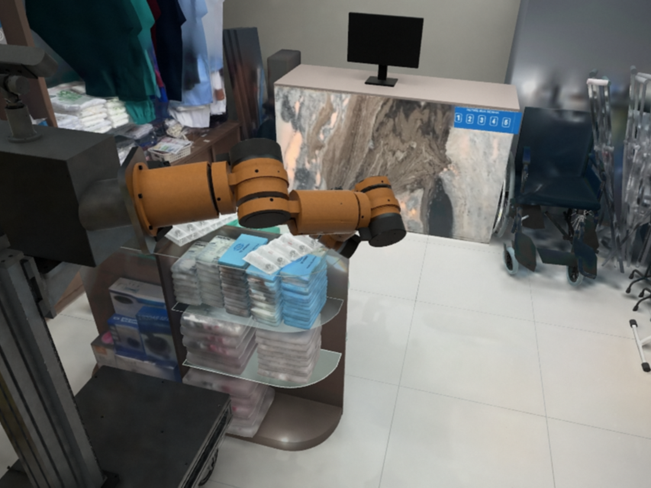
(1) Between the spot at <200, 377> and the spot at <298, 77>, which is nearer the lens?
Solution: The spot at <200, 377>.
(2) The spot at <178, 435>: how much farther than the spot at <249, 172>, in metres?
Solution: 0.596m.
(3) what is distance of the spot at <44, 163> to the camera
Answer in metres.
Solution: 1.048m.
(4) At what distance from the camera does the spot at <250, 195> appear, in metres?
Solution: 1.106m.
